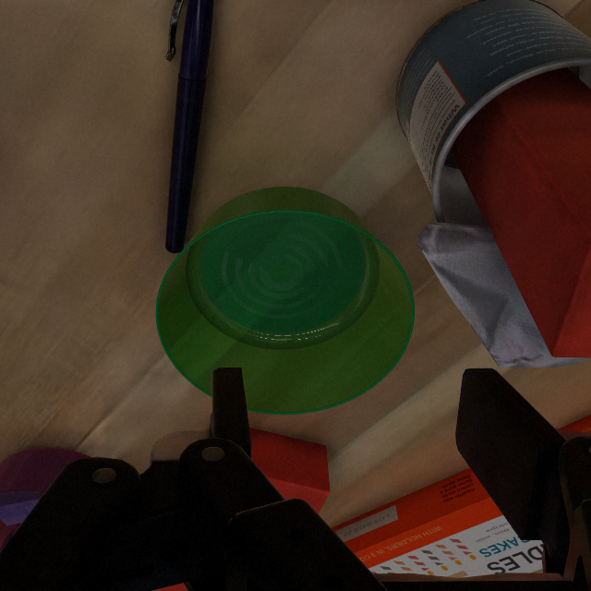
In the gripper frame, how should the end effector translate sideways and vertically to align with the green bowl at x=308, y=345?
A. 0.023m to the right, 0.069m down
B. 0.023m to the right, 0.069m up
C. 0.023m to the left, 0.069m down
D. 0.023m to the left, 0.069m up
A. 0.023m to the right, 0.069m down
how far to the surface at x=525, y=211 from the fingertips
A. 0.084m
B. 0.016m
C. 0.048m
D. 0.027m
A. 0.084m
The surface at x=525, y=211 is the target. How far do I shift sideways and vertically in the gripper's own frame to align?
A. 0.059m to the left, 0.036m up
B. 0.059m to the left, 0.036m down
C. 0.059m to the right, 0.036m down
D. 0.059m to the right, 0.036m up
D. 0.059m to the right, 0.036m up
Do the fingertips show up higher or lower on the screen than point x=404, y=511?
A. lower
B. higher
B. higher
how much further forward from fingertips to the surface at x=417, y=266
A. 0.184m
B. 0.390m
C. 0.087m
A. 0.184m
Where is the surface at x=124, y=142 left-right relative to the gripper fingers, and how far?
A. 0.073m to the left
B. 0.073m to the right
A. 0.073m to the left
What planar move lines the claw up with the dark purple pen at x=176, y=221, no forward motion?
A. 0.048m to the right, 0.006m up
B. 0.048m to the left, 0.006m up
B. 0.048m to the left, 0.006m up
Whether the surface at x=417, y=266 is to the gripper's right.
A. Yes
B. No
A. Yes
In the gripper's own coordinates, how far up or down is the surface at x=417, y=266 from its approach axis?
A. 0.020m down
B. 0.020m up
A. 0.020m down
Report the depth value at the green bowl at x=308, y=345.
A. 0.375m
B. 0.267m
A. 0.375m
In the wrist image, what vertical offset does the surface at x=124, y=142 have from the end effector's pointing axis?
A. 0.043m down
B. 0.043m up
B. 0.043m up
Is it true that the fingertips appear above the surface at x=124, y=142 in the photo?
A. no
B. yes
A. no
